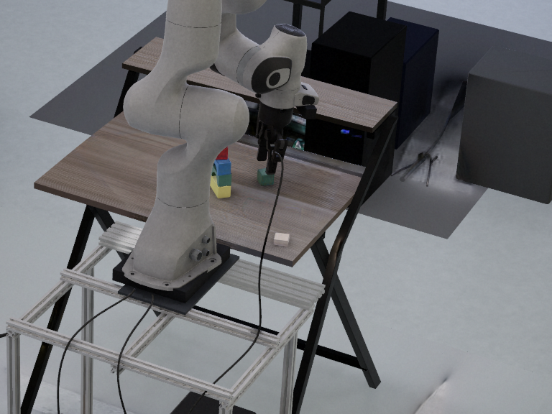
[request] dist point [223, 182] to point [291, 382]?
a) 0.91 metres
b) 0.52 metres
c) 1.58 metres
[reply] b)
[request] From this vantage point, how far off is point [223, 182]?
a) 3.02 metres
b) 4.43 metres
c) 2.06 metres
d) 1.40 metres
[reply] b)
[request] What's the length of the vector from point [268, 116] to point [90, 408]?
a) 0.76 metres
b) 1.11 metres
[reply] a)
